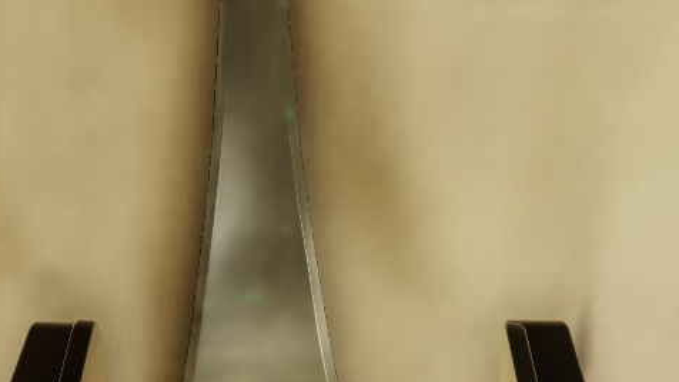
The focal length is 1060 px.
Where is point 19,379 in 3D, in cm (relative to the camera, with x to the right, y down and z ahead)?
(-3.0, 1.8, 9.9)

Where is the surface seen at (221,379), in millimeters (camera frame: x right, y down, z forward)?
(-13, 22, 121)

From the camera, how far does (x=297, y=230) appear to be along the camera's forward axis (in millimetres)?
118

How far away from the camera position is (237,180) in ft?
0.384

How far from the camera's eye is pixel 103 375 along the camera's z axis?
0.360 ft

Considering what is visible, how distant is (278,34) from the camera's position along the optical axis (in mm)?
114

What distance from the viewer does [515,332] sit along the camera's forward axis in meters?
0.105

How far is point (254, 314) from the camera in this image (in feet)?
0.393

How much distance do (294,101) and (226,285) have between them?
0.072 ft

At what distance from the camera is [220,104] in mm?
116

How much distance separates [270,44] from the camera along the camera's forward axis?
0.376 ft

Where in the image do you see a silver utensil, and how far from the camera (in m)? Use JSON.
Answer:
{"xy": [233, 349], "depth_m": 0.121}
